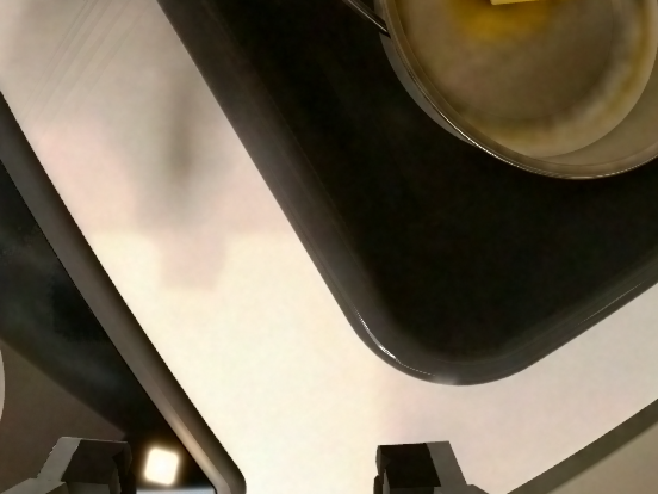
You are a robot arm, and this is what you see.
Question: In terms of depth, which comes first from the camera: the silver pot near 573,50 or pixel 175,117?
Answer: pixel 175,117

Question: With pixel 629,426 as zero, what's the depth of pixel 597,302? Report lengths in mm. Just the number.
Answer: -159

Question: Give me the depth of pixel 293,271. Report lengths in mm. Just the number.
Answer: 172

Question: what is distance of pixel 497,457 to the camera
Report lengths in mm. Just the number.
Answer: 187

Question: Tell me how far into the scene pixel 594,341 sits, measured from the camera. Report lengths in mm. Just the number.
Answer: 182

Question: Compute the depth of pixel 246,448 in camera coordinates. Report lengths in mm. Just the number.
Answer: 181

